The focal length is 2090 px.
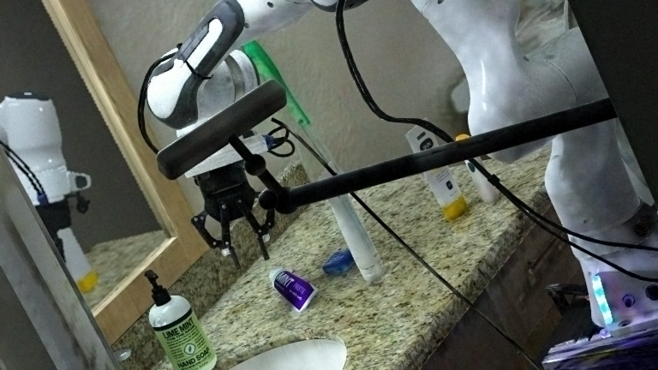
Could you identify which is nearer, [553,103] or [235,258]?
[553,103]

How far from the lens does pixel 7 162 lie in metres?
2.347

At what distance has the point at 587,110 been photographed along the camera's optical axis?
2263mm

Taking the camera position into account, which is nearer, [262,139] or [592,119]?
[592,119]

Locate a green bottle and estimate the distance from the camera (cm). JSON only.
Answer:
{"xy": [181, 337], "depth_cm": 319.1}

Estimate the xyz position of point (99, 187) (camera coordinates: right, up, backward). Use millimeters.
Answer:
(-367, -3, -3343)

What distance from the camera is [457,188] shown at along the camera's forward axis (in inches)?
132.39

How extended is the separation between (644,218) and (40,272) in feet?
2.900

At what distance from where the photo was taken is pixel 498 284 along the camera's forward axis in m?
3.229

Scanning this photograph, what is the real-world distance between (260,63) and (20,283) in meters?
1.416

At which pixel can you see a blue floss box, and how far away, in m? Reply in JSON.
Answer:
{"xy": [335, 265], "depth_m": 3.365}

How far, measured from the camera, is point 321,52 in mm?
3876

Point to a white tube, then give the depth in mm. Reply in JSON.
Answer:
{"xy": [442, 176], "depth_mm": 3345}

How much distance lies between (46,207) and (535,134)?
116.2cm

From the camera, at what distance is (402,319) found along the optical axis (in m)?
3.081

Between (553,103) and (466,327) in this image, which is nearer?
(553,103)

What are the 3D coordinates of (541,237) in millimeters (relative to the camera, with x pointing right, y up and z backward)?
(340, -84, -3348)

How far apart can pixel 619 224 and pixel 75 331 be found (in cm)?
82.0

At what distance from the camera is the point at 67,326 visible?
92.74 inches

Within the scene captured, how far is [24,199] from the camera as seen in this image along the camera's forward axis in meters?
2.358
